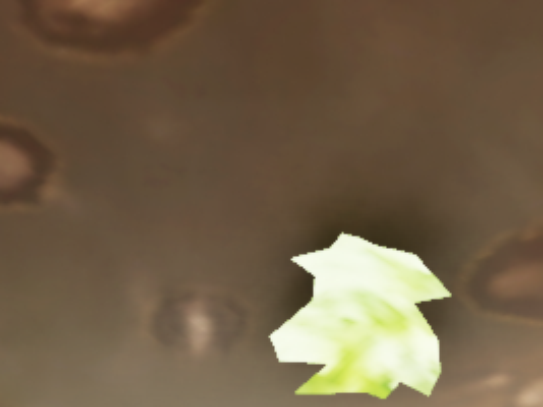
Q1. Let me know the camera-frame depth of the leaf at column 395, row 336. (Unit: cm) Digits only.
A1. 12.0

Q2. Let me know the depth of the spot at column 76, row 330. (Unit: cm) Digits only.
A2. 12.4

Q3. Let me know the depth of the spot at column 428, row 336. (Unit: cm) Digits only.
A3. 11.8

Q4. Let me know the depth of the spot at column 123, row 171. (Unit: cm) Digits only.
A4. 10.8

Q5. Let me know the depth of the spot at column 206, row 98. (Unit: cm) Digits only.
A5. 10.2

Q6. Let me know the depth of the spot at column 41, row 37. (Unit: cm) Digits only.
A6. 9.8

